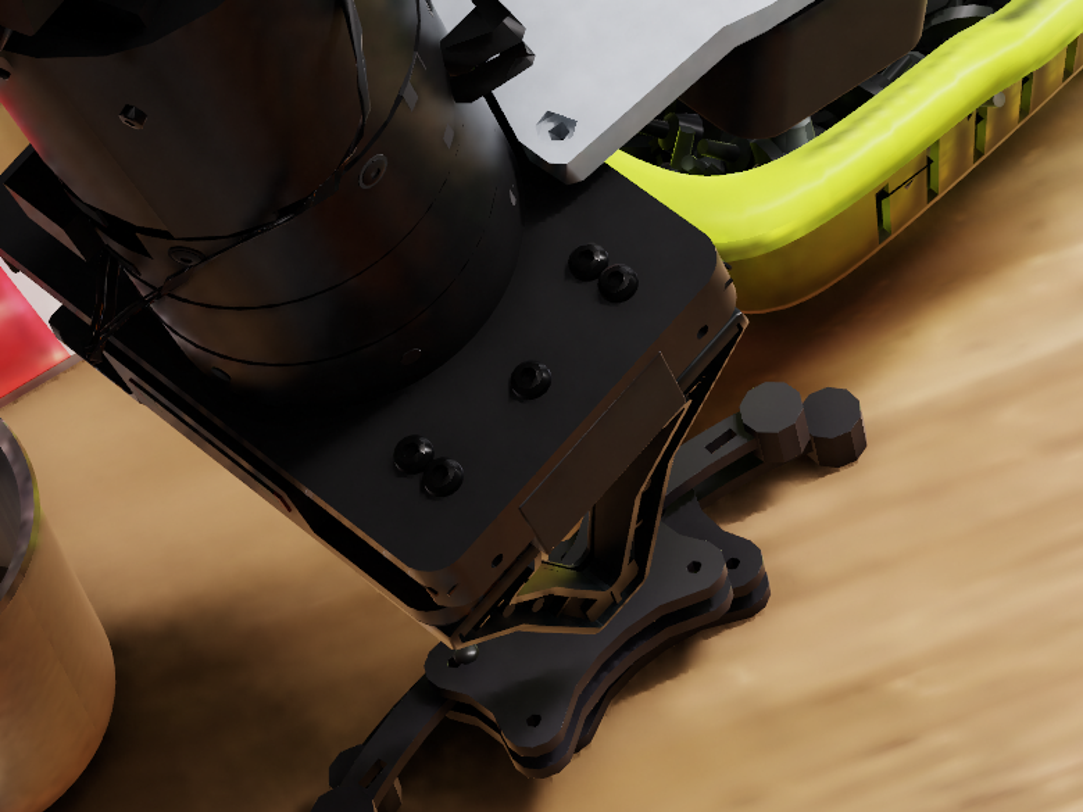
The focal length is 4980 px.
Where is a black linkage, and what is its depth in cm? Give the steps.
Location: (551, 682)
Opposite edges: (311, 811), (730, 580)
Span in the image = sqrt((730 - 311)^2 + (811 - 580)^2) = 478 px
Physical span ≈ 8.0 cm
Distance from the camera = focal length * physical span / span in the image = 4980 * 8.0 / 478 = 83.3 cm
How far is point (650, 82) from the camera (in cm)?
72.0
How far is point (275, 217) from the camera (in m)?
0.671
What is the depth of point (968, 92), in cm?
83.9
